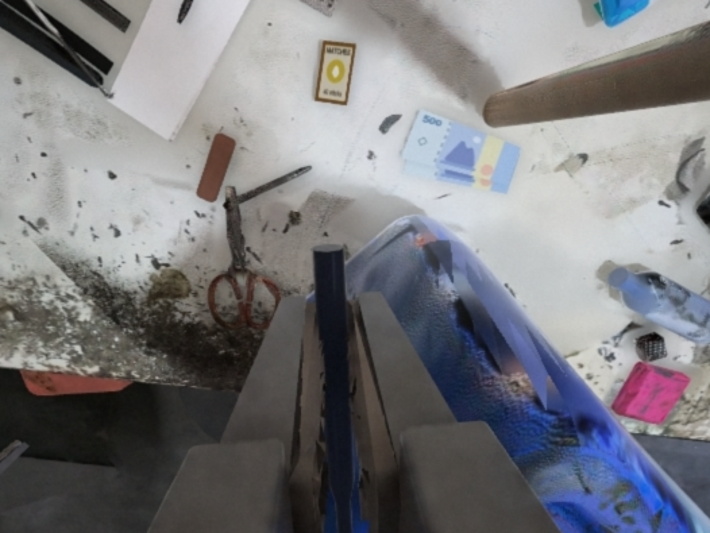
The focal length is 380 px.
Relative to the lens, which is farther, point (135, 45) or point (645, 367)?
point (645, 367)

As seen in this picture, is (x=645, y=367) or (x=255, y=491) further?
(x=645, y=367)

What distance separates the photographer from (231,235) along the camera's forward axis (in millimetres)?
468

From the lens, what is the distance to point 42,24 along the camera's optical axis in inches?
14.99

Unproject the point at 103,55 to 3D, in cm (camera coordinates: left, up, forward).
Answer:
(26.5, 22.1, 39.4)

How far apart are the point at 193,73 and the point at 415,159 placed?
0.262 meters

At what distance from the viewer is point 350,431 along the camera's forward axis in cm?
6.8

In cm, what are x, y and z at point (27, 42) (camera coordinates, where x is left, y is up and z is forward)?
(33.8, 23.1, 38.6)

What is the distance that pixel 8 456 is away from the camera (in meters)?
0.245

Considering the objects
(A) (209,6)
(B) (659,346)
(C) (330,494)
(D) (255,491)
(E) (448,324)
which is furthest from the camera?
(B) (659,346)

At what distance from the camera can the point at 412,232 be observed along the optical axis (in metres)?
0.380

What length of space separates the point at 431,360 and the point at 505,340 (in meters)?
0.041

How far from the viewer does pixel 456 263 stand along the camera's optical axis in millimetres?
289

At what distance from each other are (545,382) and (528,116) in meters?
0.268

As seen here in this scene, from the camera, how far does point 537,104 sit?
0.321 metres

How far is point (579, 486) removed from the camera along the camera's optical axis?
0.155 metres

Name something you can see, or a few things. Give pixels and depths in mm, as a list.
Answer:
- scissors (238, 263): 484 mm
- blue banknotes (440, 132): 437 mm
- white paper slip (150, 69): 402 mm
- long brown cylinder (649, 81): 210 mm

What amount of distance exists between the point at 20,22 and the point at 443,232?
477 mm
